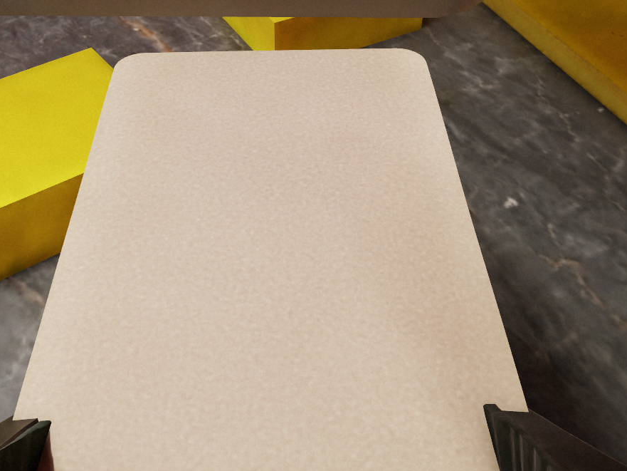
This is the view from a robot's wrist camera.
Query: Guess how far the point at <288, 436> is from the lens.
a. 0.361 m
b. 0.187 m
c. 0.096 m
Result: c. 0.096 m
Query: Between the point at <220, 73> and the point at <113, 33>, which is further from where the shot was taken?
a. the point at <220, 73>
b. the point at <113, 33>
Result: b. the point at <113, 33>
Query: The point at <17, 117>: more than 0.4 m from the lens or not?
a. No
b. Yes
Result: a. No
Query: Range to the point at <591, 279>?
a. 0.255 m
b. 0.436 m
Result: a. 0.255 m
